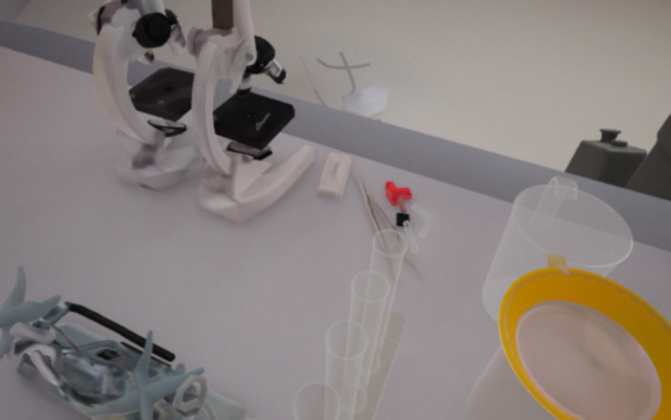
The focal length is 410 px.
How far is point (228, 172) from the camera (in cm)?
48.5
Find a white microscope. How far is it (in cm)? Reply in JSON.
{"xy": [216, 54], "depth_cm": 40.3}
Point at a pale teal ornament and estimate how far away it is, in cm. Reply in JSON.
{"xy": [125, 371], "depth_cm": 33.5}
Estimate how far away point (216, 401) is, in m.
0.325
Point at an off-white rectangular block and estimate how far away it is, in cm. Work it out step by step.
Location: (336, 161)
Edge pixels: (322, 172), (346, 179)
Span in the image = sqrt((346 - 322)^2 + (179 - 172)^2) = 25 px
Real span: about 3.5 cm
Depth = focal length * real span / span in the image = 410 * 3.5 / 25 = 57.4 cm
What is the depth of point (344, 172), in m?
0.556
